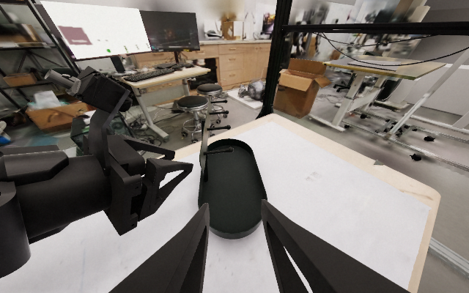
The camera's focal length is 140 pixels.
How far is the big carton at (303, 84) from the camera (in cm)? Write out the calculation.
Actual size: about 77.1 cm
Edge pixels: (298, 118), (308, 60)
Size in pixels = sqrt((308 - 298)^2 + (118 - 60)^2) = 59 px
Distance = focal length * actual size / size in pixels = 140 * 77.1 / 59 = 182.9 cm
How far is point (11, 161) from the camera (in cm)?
9.1
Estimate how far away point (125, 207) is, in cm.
11.9
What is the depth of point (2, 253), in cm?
8.1
